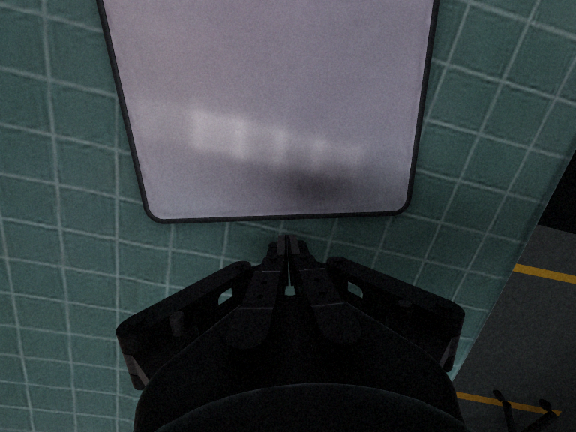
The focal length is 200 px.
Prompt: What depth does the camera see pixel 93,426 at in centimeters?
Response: 24.5 cm

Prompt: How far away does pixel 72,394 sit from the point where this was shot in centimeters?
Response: 23.0 cm

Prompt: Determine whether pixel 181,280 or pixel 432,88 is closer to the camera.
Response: pixel 432,88

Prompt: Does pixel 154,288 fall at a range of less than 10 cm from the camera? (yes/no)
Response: no

